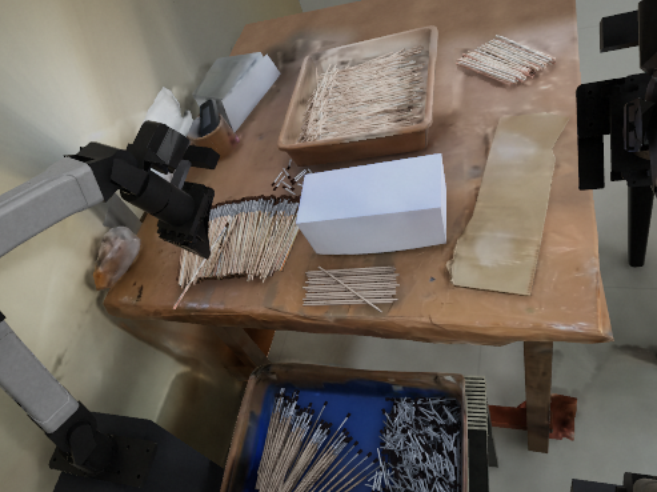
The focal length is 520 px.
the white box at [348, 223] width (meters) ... 0.145
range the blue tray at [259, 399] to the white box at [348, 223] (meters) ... 0.426
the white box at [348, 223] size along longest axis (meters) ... 0.235
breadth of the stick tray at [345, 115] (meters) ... 0.298
